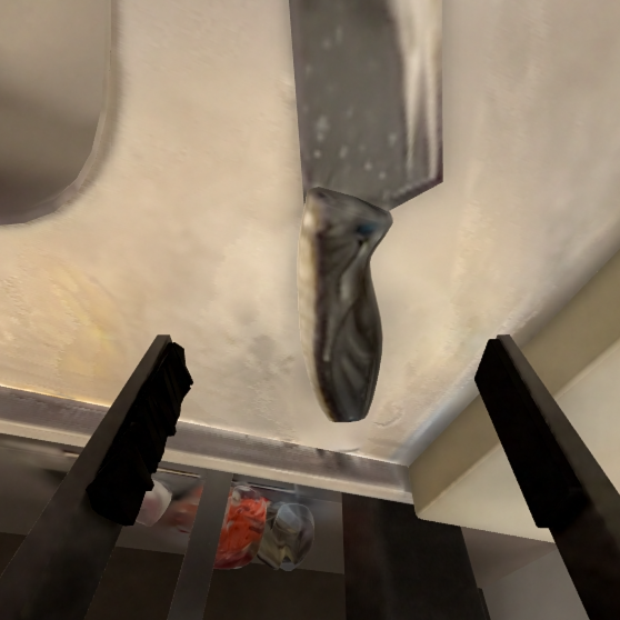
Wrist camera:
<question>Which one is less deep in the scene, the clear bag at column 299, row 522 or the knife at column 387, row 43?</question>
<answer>the knife</answer>
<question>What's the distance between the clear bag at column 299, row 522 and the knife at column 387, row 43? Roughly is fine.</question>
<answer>113 cm</answer>
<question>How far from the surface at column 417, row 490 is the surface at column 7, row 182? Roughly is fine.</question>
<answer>29 cm</answer>
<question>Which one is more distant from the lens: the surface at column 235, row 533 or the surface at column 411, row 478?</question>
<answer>the surface at column 235, row 533</answer>
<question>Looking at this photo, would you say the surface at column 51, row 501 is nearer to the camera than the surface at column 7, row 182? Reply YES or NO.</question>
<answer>YES</answer>
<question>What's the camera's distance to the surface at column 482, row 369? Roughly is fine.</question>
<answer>11 cm</answer>
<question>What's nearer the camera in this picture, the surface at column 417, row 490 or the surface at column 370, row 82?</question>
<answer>the surface at column 370, row 82</answer>
